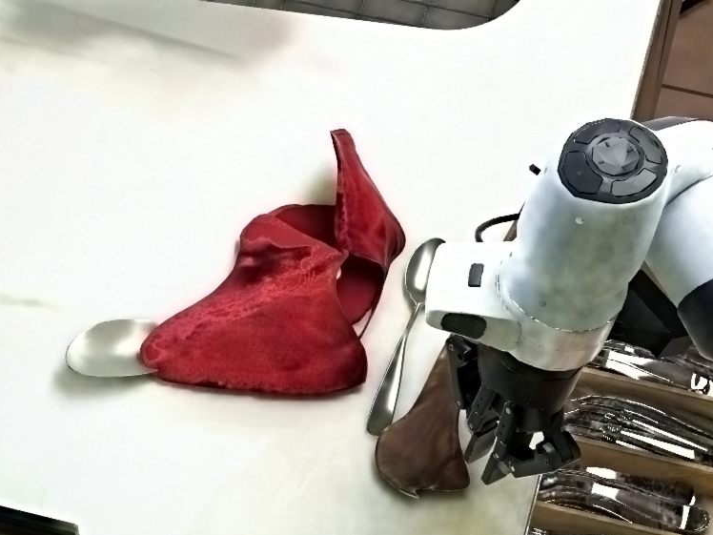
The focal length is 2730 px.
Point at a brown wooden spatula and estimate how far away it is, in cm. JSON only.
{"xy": [435, 458], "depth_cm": 211.2}
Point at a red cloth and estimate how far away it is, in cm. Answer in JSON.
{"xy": [257, 340], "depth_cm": 213.5}
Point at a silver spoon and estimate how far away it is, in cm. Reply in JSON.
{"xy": [425, 252], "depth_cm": 219.1}
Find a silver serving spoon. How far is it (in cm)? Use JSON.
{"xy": [103, 341], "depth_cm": 215.1}
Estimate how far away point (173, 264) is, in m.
2.20
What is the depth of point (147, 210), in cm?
222.3
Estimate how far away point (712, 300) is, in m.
1.79
